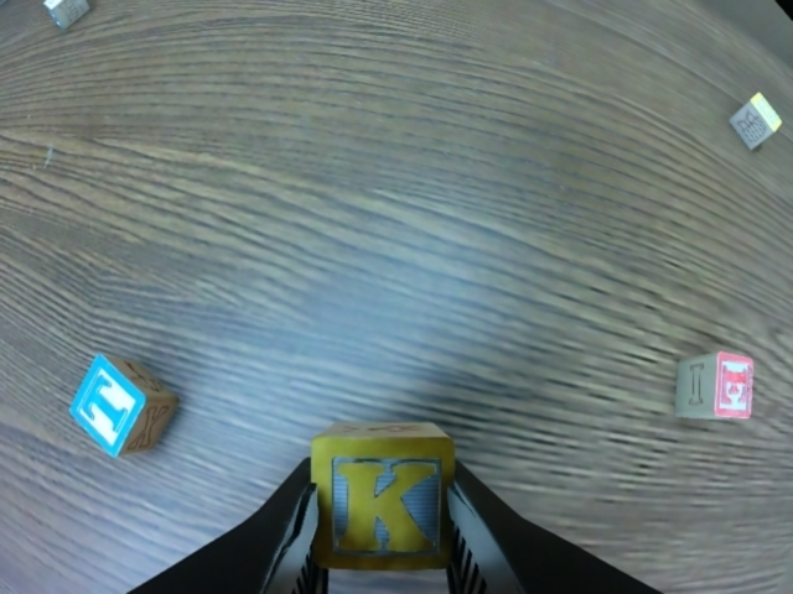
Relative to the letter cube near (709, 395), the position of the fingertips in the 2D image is lower.
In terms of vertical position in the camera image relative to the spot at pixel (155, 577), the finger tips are further up.
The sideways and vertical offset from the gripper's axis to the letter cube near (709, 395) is 5.8 in to the right and 0.6 in down.
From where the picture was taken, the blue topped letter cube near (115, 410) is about 4.8 in away.
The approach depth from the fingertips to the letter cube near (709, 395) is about 1.7 in.
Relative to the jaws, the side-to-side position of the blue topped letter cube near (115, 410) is 4.0 in to the left.
